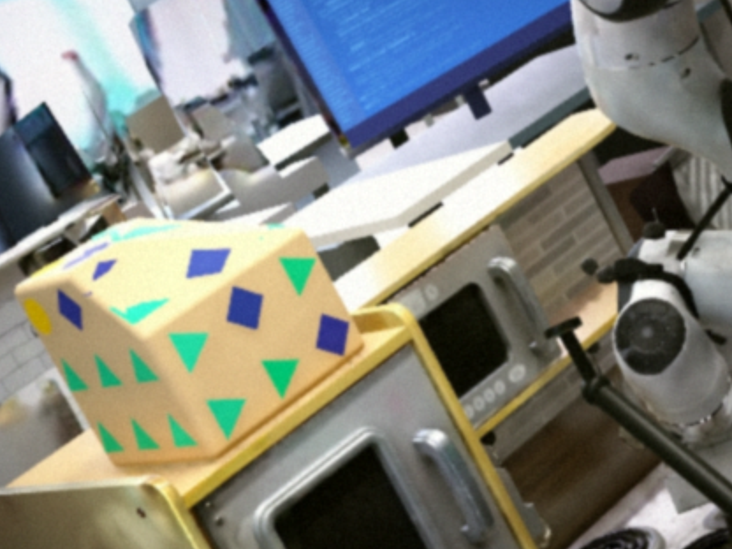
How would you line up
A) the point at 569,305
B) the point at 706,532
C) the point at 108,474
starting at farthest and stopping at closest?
the point at 569,305
the point at 706,532
the point at 108,474

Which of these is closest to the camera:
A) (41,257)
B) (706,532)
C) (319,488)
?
(319,488)

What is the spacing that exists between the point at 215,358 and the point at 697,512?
31.19 inches

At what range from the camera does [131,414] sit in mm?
1474

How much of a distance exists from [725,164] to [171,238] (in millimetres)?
508

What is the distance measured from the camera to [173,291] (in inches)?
56.08

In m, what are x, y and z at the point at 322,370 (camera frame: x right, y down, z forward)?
(-0.035, 0.078, 1.480)

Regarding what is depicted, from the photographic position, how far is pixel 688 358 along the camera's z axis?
1.649 metres

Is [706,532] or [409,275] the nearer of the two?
[409,275]

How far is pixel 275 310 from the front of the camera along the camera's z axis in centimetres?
145.9

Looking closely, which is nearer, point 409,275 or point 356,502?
point 356,502

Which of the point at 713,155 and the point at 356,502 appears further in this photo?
the point at 713,155

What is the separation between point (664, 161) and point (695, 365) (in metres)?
0.898

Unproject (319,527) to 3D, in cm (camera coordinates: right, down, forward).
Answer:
(-3.7, 20.2, 144.6)

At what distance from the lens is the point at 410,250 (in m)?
1.908

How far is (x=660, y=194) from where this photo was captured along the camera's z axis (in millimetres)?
2421

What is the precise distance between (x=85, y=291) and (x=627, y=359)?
522 mm

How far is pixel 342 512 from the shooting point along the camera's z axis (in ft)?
4.790

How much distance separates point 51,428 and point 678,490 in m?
2.049

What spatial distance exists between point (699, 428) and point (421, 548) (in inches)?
14.91

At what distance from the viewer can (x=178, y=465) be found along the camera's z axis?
1464mm

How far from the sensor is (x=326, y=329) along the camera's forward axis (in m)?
1.484

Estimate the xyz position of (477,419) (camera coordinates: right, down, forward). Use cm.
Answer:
(11.4, 14.8, 184.5)
